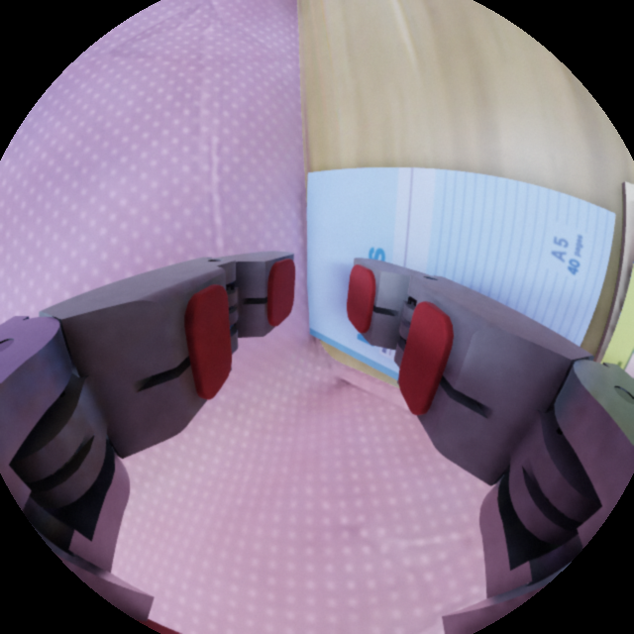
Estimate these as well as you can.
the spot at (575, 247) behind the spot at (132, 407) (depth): 2.2 cm.
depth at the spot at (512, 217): 8.4 cm.
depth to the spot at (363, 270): 11.0 cm.
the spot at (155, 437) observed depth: 4.6 cm.
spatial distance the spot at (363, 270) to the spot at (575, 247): 10.9 cm.
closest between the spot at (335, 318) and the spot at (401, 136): The spot at (401, 136).
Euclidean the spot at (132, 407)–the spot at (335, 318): 17.3 cm.
